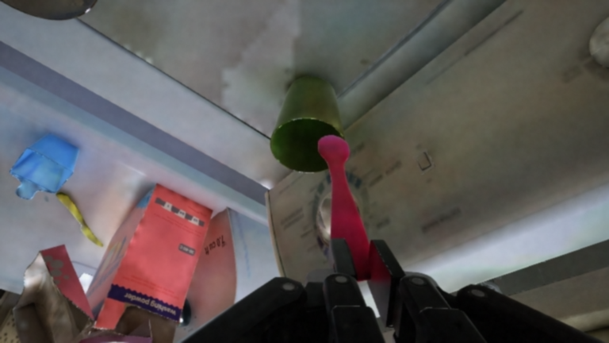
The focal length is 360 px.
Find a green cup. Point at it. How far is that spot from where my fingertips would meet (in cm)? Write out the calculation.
Where the fingertips would meet: at (355, 259), depth ≈ 16.9 cm
Green cup: at (311, 102), depth ≈ 35.0 cm
Forward = object depth - fingertip depth = 35.0 - 16.9 = 18.1 cm
Right of the fingertips ≈ -1.7 cm
Down from the fingertips ≈ -10.9 cm
Total distance = √(forward² + right² + down²) = √(18.1² + (-1.7)² + (-10.9)²) = 21.2 cm
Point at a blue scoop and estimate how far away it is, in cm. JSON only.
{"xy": [56, 156], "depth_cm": 47.3}
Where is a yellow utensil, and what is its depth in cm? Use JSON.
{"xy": [91, 237], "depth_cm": 68.7}
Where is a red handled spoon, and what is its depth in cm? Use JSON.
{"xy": [355, 232], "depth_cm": 18.7}
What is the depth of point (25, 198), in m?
0.53
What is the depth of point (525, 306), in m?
0.11
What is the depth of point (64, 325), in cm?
46.2
